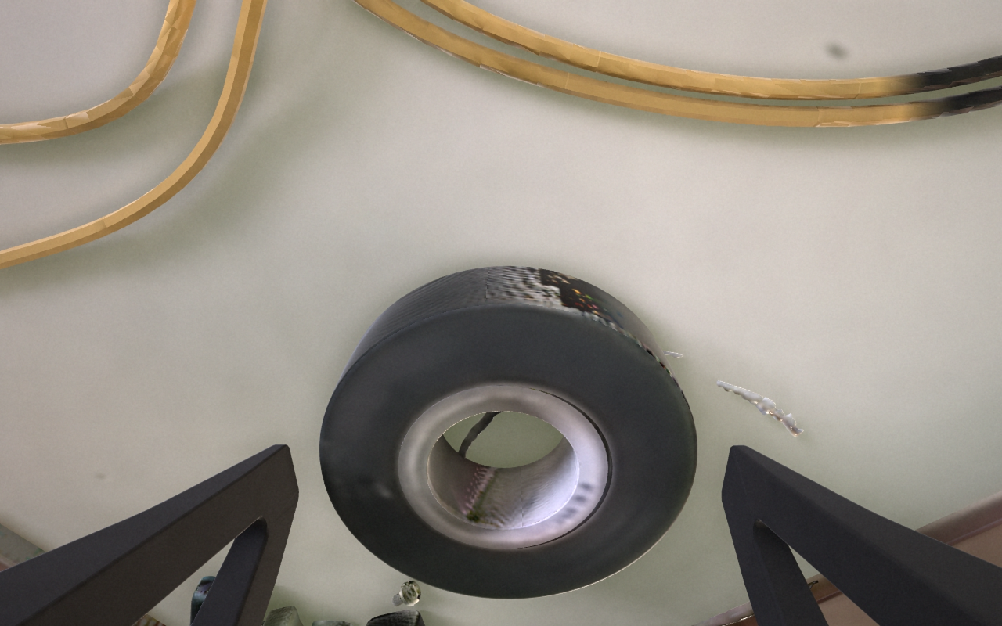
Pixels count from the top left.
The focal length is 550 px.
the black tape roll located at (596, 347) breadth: 7.6 cm
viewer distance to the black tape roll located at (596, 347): 10.0 cm
